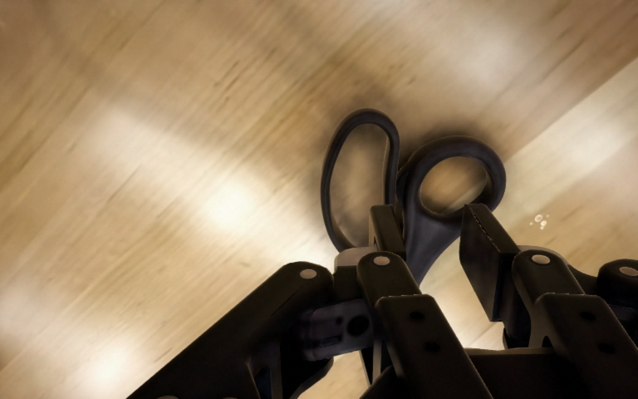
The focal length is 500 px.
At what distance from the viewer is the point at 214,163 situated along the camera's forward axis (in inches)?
7.88

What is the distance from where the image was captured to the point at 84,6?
0.586 feet

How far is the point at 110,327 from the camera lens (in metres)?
0.231

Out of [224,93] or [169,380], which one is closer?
[169,380]

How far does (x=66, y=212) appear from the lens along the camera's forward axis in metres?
0.209

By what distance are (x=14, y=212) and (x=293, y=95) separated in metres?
0.128

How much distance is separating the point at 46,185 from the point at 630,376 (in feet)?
0.680

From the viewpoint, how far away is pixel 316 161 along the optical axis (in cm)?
19.9

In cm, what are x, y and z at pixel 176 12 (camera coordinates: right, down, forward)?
(-5.1, -6.7, 17.9)

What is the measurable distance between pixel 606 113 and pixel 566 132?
1.6 cm

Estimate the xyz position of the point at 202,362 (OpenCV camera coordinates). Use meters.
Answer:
(-0.021, 0.029, 0.089)

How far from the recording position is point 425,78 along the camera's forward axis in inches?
7.34

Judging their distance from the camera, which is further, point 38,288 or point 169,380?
point 38,288

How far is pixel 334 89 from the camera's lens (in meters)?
0.188

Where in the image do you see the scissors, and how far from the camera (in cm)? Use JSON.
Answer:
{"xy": [422, 230], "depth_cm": 19.8}

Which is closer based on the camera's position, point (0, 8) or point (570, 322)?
point (570, 322)

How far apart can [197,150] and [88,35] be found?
0.056 meters

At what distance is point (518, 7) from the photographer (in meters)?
0.177
